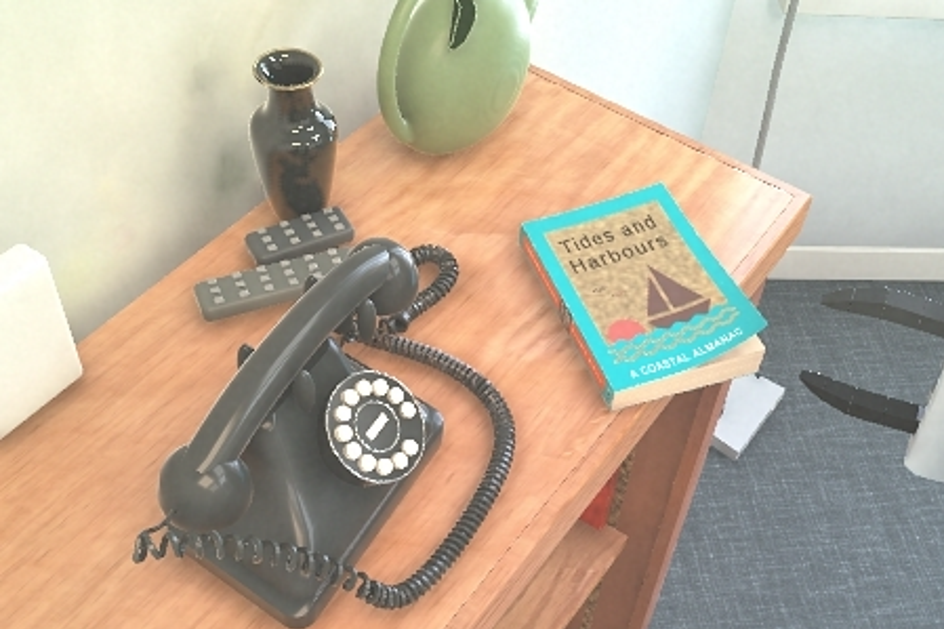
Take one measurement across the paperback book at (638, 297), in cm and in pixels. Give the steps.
Physical size ≈ 14.1 cm
Opposite edges: (570, 335), (714, 257)
Apparent size = √((714 - 570)² + (335 - 257)²) = 164 px
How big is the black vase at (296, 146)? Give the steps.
Physical size ≈ 13.6 cm
Opposite edges: (273, 50), (312, 212)
Apparent size = √((312 - 273)² + (212 - 50)²) = 167 px
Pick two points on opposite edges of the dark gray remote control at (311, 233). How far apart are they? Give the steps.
Physical size ≈ 8.6 cm
Opposite edges: (249, 252), (348, 222)
Apparent size = √((348 - 249)² + (252 - 222)²) = 103 px
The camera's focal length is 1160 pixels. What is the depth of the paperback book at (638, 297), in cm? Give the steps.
Depth = focal length × physical size / apparent size = 1160 × 14.1 / 164 = 99.7 cm
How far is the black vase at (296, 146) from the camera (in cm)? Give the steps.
Depth = focal length × physical size / apparent size = 1160 × 13.6 / 167 = 94.5 cm
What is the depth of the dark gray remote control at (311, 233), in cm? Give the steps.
Depth = focal length × physical size / apparent size = 1160 × 8.6 / 103 = 96.9 cm
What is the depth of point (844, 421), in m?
2.327
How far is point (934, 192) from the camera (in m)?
2.420
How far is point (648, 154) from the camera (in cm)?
111.0
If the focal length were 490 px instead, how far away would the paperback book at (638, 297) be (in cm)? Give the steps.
Depth = focal length × physical size / apparent size = 490 × 14.1 / 164 = 42.1 cm
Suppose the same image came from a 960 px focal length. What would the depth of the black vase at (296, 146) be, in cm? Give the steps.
Depth = focal length × physical size / apparent size = 960 × 13.6 / 167 = 78.2 cm
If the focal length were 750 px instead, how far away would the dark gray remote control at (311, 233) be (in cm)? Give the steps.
Depth = focal length × physical size / apparent size = 750 × 8.6 / 103 = 62.6 cm
